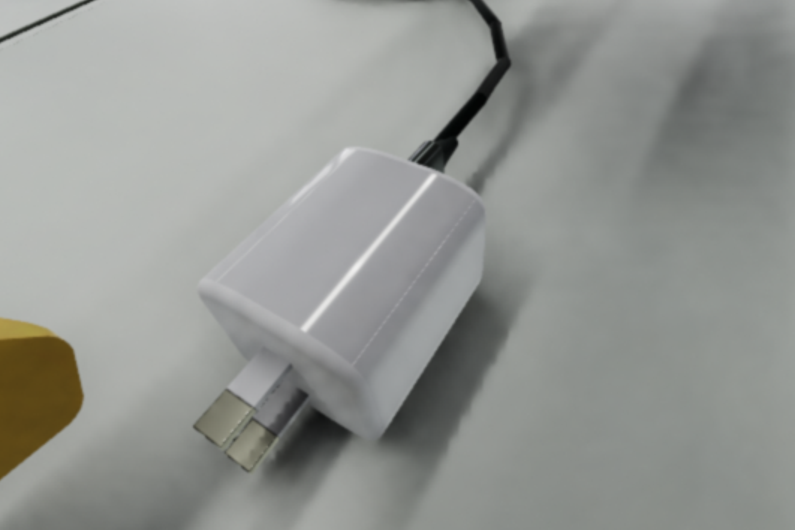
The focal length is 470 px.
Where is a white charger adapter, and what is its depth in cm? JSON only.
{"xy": [397, 267], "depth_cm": 7.5}
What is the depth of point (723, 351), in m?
0.098
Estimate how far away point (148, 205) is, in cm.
13.8
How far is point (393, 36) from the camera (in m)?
0.198
